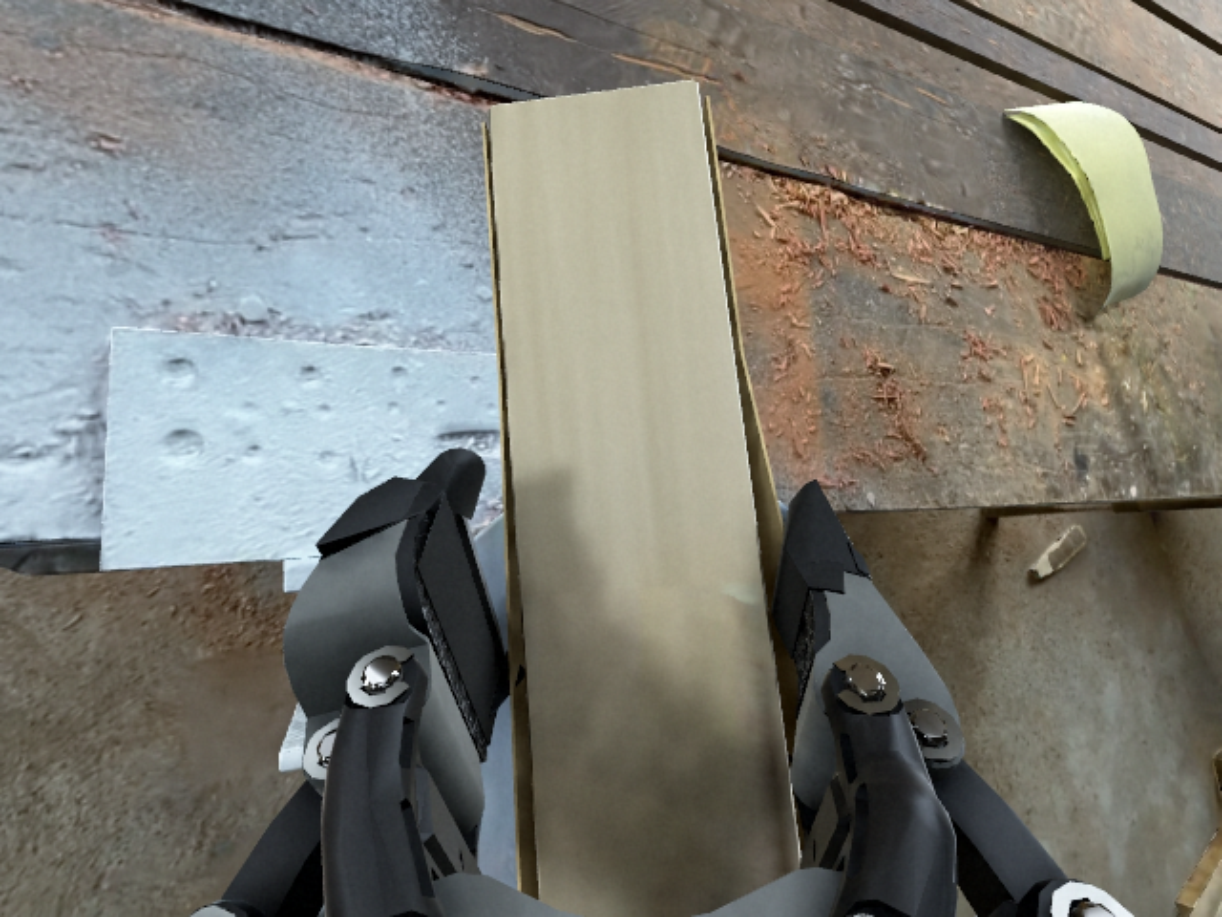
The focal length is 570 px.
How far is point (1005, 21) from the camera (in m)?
0.561
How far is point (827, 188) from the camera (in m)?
0.423
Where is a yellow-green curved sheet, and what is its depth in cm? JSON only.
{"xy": [1121, 182], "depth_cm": 53.3}
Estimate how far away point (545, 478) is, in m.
0.124
